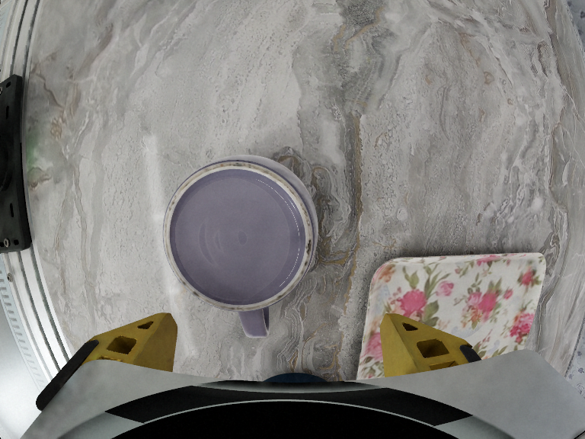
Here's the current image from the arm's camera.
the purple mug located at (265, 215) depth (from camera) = 13.2 cm
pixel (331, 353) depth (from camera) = 23.4 cm
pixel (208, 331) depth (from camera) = 22.9 cm
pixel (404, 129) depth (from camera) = 20.9 cm
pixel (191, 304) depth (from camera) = 22.5 cm
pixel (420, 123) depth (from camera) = 20.9 cm
